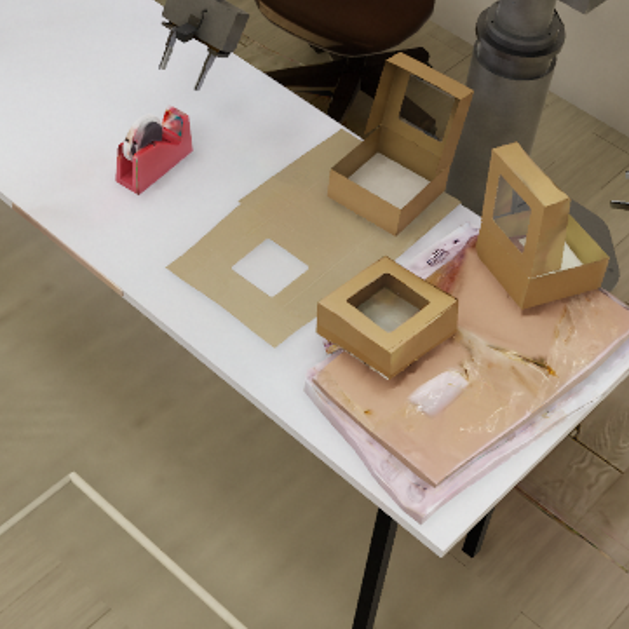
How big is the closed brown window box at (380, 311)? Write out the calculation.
Physical size: about 17.9 cm
Edges: (340, 285), (434, 346)
Size in pixels = sqrt((434 - 340)^2 + (346 - 285)^2) = 112 px
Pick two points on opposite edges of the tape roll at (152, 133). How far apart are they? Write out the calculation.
Physical size: about 8.1 cm
Edges: (123, 147), (160, 122)
Size in pixels = sqrt((160 - 123)^2 + (147 - 122)^2) = 45 px
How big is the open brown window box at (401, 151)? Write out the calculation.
Physical size: about 28.9 cm
Edges: (367, 219), (441, 73)
Size in pixels = sqrt((441 - 367)^2 + (219 - 73)^2) = 164 px
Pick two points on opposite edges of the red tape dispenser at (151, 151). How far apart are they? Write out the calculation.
Physical size: about 17.6 cm
Edges: (115, 181), (189, 120)
Size in pixels = sqrt((189 - 115)^2 + (181 - 120)^2) = 96 px
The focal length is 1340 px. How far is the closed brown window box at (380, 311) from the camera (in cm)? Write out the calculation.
Distance = focal length * physical size / size in pixels = 1340 * 17.9 / 112 = 214.2 cm
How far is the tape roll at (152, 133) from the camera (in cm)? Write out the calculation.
Distance = focal length * physical size / size in pixels = 1340 * 8.1 / 45 = 241.2 cm
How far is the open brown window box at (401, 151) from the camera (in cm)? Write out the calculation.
Distance = focal length * physical size / size in pixels = 1340 * 28.9 / 164 = 236.1 cm
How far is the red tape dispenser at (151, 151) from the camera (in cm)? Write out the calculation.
Distance = focal length * physical size / size in pixels = 1340 * 17.6 / 96 = 245.7 cm
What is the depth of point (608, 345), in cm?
221.5
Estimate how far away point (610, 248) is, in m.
2.988
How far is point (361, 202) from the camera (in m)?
2.404
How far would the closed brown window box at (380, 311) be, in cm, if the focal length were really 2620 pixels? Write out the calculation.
Distance = focal length * physical size / size in pixels = 2620 * 17.9 / 112 = 418.7 cm
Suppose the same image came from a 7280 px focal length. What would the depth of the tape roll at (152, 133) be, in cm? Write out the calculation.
Distance = focal length * physical size / size in pixels = 7280 * 8.1 / 45 = 1310.4 cm
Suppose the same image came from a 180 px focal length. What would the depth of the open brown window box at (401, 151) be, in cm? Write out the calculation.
Distance = focal length * physical size / size in pixels = 180 * 28.9 / 164 = 31.7 cm
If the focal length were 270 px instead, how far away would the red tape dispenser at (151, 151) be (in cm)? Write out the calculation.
Distance = focal length * physical size / size in pixels = 270 * 17.6 / 96 = 49.5 cm
